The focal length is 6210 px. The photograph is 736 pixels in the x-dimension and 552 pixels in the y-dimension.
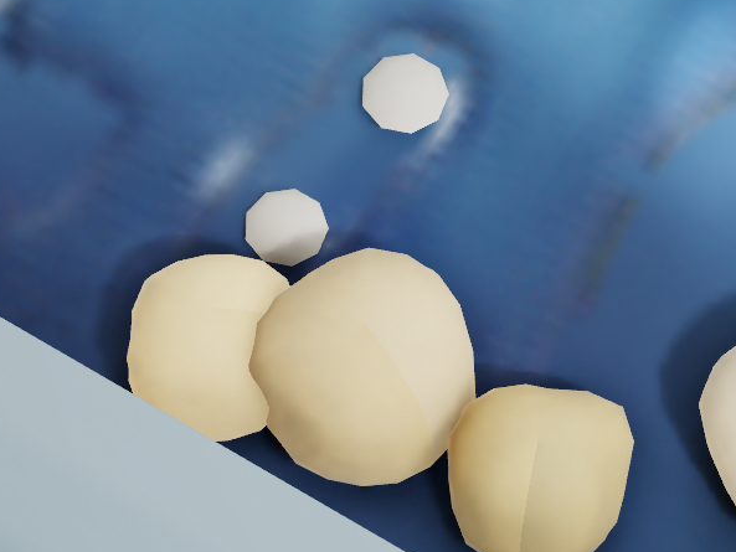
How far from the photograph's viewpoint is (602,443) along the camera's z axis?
84.2 centimetres

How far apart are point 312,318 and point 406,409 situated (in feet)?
0.058

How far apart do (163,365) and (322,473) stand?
27 mm

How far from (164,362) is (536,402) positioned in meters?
0.051

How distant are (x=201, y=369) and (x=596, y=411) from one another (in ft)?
0.177

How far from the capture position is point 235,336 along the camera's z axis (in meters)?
0.843

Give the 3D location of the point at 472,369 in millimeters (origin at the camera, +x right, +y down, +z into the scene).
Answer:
(14, 13, 851)

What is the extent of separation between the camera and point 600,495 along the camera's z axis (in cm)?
84.1

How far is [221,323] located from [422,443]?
0.032 meters

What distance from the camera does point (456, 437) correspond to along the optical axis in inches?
33.31

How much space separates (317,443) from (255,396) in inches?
0.47

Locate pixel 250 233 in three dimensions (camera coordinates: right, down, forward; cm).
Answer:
(-1.7, -0.6, 87.4)

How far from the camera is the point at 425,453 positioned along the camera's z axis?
84.8 centimetres

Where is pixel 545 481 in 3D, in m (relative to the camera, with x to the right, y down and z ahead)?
(0.024, 0.028, 0.837)

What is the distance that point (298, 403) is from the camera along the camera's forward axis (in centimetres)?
83.8

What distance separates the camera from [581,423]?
840 mm

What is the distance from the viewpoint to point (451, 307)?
843 mm

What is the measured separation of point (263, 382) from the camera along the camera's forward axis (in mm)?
843
